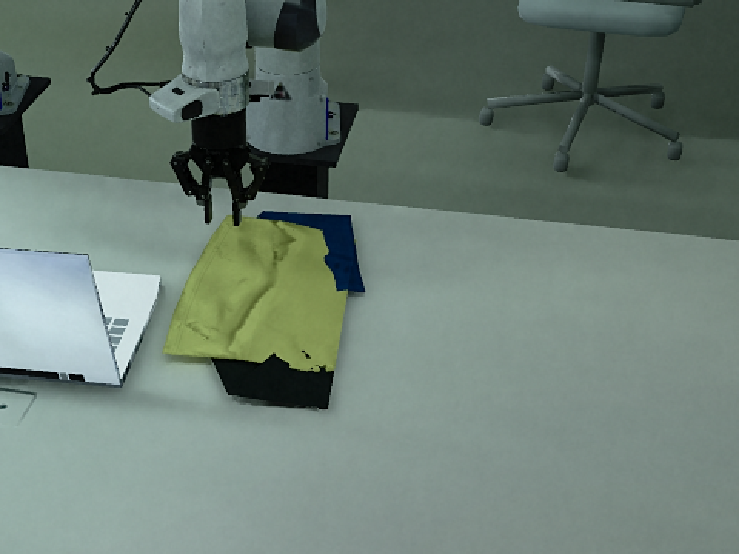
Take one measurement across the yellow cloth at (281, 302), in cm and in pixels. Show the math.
Physical size ≈ 23.9 cm
Opposite edges: (189, 274), (343, 322)
Size in pixels = sqrt((343 - 189)^2 + (322 - 274)^2) = 161 px
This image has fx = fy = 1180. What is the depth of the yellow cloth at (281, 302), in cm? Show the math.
Distance from the camera = focal length * physical size / size in pixels = 1180 * 23.9 / 161 = 175.2 cm
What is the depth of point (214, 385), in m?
1.521
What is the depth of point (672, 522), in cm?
130.4
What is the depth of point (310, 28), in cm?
153.5
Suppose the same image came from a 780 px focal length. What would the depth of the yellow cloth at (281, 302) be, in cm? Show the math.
Distance from the camera = focal length * physical size / size in pixels = 780 * 23.9 / 161 = 115.8 cm
